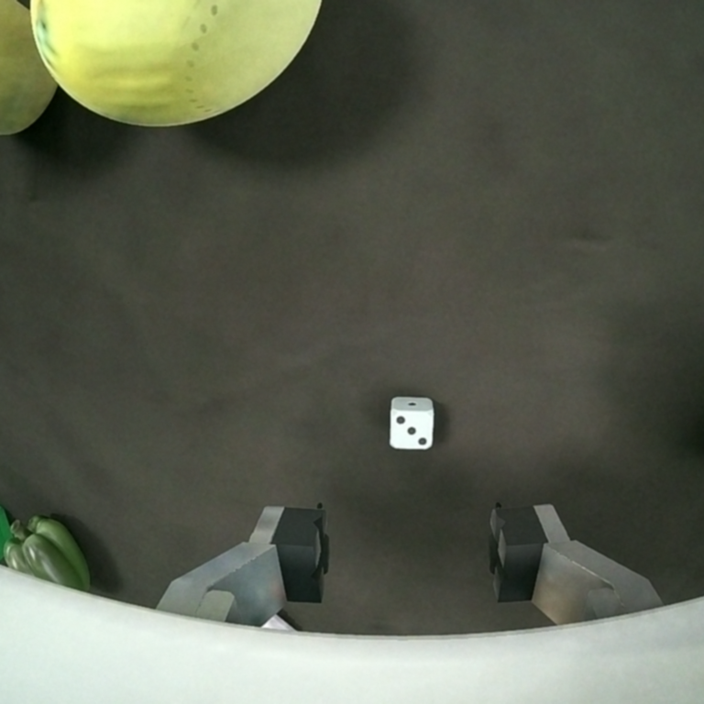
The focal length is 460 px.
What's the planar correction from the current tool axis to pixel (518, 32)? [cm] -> Move 4.3 centimeters right and 15.4 centimeters up.
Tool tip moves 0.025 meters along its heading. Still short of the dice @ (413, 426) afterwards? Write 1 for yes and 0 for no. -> 1
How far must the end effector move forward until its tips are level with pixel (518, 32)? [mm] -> It's 77 millimeters.
